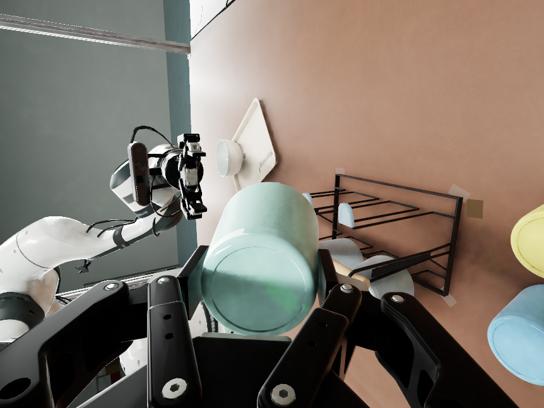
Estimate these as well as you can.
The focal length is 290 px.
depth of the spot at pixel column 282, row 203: 0.172 m
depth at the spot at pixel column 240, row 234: 0.136 m
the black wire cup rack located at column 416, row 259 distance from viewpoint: 0.334 m
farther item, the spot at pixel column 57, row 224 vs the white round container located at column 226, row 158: the white round container located at column 226, row 158
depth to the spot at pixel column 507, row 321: 0.257 m
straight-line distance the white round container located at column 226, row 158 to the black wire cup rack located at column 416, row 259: 0.765 m
